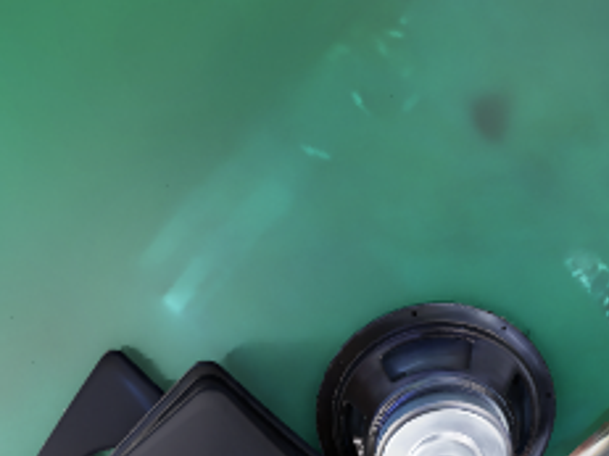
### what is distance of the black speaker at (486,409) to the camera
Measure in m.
0.321 meters

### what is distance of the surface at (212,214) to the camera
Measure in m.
0.436 meters

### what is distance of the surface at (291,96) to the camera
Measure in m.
0.419 meters

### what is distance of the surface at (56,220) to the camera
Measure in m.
0.467 meters

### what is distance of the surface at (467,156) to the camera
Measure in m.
0.395 meters

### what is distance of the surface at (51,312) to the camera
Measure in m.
0.474 meters

